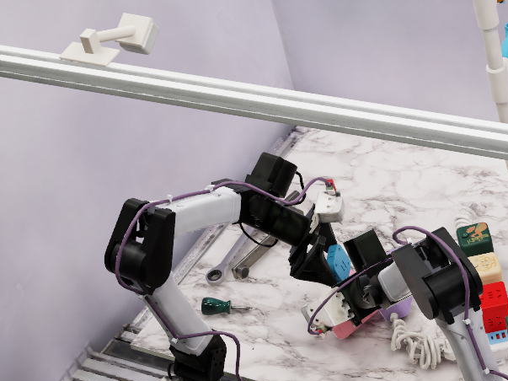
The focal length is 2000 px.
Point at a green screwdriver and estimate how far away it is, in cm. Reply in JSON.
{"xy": [227, 307], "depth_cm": 363.0}
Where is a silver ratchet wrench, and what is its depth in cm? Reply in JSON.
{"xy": [237, 245], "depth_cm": 375.0}
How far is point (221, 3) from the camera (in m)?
3.78
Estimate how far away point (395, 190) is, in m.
3.81
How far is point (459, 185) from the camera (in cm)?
378.5
